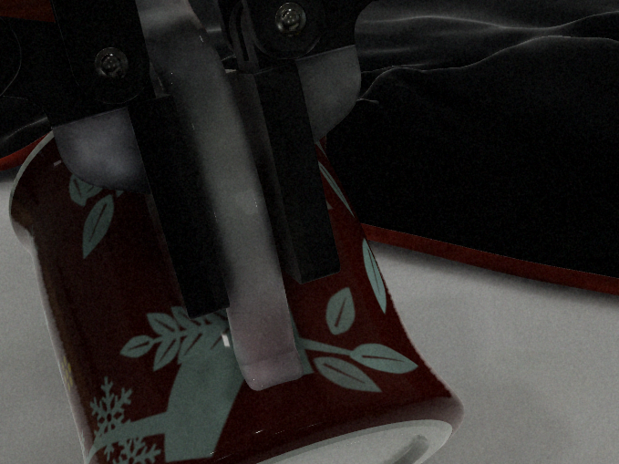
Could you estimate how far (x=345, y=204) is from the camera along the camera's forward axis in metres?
0.196

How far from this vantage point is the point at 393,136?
1.129 feet

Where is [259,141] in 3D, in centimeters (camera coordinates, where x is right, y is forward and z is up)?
(-0.9, 13.9, 1.6)

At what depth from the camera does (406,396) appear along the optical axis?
15.6cm

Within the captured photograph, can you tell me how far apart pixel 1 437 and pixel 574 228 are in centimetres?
23.2

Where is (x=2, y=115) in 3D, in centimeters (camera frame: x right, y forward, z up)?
(-16.8, 42.6, 6.4)

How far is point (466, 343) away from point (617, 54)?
12.6 centimetres

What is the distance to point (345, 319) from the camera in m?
0.165

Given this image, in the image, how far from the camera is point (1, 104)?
0.429 metres

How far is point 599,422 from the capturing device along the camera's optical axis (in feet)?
0.872

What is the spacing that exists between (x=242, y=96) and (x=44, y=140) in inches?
2.66

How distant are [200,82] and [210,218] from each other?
0.023 meters

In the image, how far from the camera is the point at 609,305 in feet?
0.998

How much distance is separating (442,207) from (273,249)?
19.6cm

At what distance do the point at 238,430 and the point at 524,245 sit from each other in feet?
0.661

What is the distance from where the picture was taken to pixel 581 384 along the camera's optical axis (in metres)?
0.278

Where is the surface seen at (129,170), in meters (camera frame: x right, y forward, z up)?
(-0.030, 0.129, 0.010)

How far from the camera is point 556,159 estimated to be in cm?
32.7
